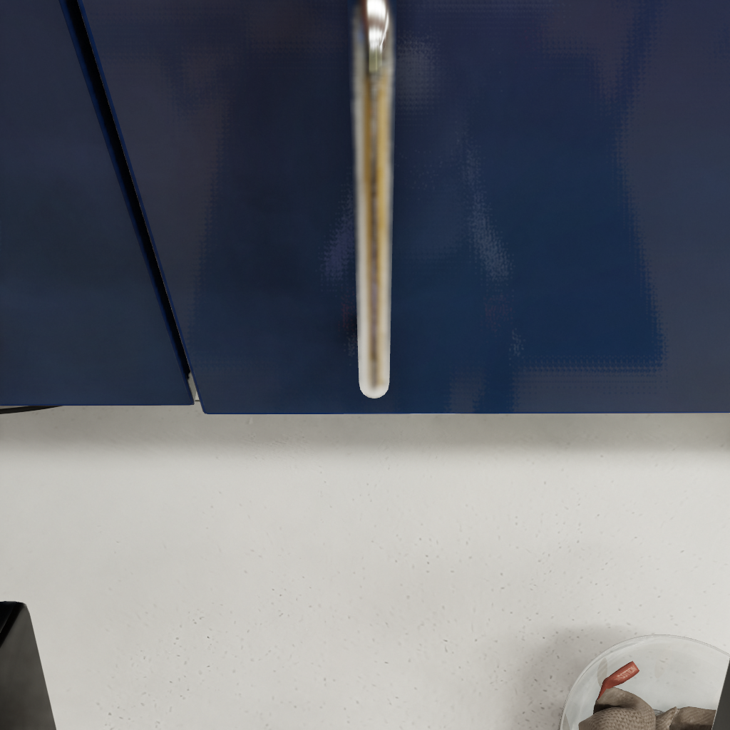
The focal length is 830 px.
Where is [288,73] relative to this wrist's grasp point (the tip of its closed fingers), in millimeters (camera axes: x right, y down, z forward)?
(-17, -83, 61)

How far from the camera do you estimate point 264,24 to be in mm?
147

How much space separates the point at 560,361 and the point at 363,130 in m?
0.123

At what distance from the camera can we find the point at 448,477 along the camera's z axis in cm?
87.9

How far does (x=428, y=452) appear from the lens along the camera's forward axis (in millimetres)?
897

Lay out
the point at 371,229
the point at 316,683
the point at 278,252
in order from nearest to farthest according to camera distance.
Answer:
1. the point at 371,229
2. the point at 278,252
3. the point at 316,683

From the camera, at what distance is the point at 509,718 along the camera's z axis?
74.0cm

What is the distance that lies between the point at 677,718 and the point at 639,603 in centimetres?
10.8

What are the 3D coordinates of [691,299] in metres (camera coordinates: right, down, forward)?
(0.083, -0.017, 0.210)

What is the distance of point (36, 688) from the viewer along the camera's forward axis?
84 millimetres

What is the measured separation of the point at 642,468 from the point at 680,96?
780 mm

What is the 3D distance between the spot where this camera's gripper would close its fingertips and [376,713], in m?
0.708

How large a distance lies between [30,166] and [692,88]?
0.137 m

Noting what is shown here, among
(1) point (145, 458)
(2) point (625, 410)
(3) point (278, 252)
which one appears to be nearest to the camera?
(3) point (278, 252)

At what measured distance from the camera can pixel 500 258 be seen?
0.648 ft

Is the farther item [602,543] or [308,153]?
[602,543]

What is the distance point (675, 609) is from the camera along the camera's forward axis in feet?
2.613

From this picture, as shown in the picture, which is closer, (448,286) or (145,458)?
(448,286)

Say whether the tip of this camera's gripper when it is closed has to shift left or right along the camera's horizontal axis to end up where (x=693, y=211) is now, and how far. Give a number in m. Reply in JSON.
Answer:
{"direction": "right", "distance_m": 0.071}

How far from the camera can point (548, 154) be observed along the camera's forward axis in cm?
17.1

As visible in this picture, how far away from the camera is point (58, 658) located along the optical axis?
771 millimetres

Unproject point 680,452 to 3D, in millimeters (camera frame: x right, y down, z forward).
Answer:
(342, 95, 896)

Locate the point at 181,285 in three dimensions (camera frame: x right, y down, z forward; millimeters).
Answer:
(-46, -20, 206)

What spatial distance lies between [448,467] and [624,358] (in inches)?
26.16

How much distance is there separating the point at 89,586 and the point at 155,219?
2.323ft

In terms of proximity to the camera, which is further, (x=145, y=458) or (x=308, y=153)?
(x=145, y=458)

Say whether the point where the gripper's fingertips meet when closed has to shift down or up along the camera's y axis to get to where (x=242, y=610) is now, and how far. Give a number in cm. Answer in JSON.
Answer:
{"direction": "down", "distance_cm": 20.8}
